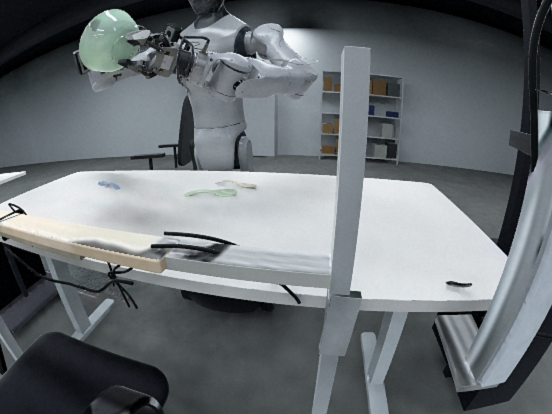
The distance separating the green bowl @ (93, 54) and the spot at pixel (184, 80) is roughly 59.9 centimetres.
The green bowl @ (93, 54) has a depth from the camera of 44.3 centimetres.
Along the camera's viewing axis, the spot at pixel (376, 241) is 52.1 centimetres out.
The range from the camera to the spot at pixel (10, 291) is 109.7 centimetres.
The estimated depth of the spot at pixel (178, 183) from the camera is 93.6 centimetres.
Going straight from the spot at pixel (178, 183) to the spot at pixel (122, 172) covers 42.7 centimetres.
Of the spot at pixel (122, 172) and the spot at pixel (46, 390), the lower depth value goes to the spot at pixel (46, 390).
